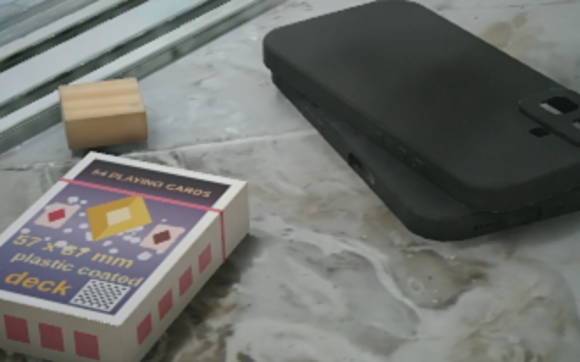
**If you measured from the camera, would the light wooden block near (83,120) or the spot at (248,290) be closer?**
The spot at (248,290)

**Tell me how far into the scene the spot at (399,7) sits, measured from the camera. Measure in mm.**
655 millimetres

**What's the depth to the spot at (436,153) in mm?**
549 millimetres

